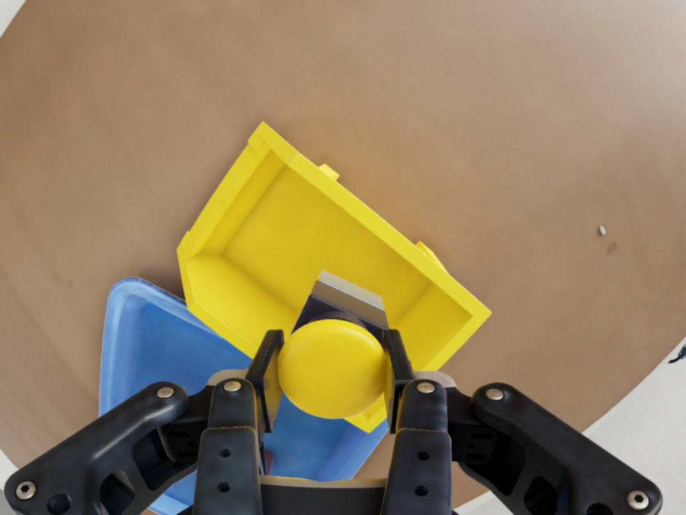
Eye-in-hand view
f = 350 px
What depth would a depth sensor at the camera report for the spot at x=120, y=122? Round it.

Roughly 0.23 m.

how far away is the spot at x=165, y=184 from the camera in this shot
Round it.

Roughly 0.25 m.

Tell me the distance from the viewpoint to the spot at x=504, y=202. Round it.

Roughly 0.25 m.

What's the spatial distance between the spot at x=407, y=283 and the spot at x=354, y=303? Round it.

Roughly 0.11 m.

